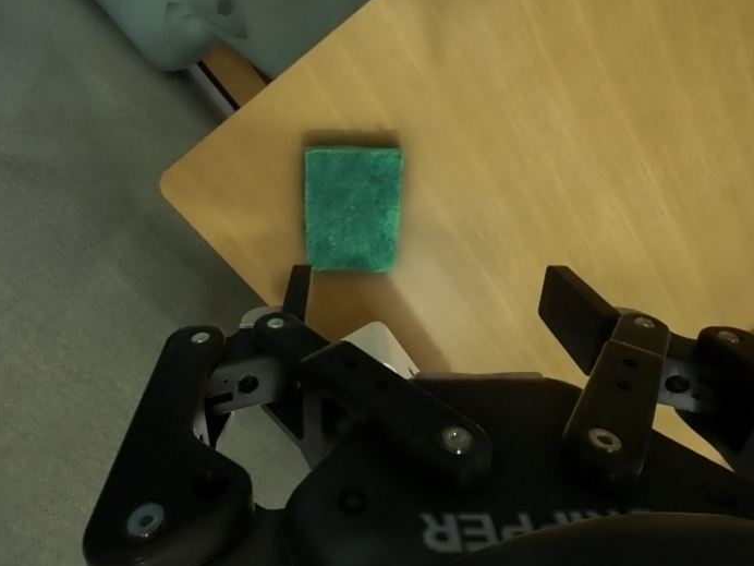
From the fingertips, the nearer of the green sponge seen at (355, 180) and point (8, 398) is the green sponge seen at (355, 180).
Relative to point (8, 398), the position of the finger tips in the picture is higher.
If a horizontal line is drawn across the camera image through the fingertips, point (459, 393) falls below it.
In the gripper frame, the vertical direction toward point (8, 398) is down.
